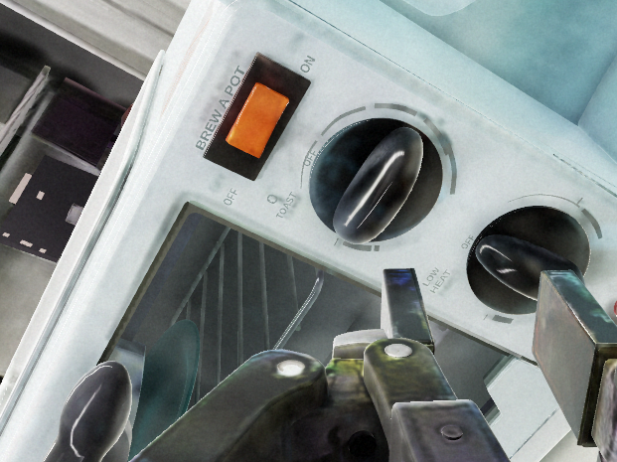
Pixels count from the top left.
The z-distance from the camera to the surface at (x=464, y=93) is 8.6 inches.
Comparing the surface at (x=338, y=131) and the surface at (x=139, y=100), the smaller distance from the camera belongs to the surface at (x=338, y=131).
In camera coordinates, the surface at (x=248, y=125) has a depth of 7.4 inches.
